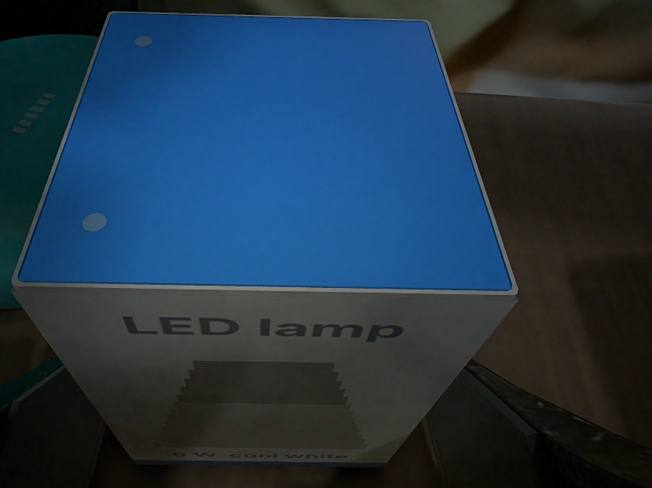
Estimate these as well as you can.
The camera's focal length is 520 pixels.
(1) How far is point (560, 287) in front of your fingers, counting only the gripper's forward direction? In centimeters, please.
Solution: 3.5 cm
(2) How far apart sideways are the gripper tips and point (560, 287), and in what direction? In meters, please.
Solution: 0.102 m right
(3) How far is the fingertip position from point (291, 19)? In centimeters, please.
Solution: 7.9 cm
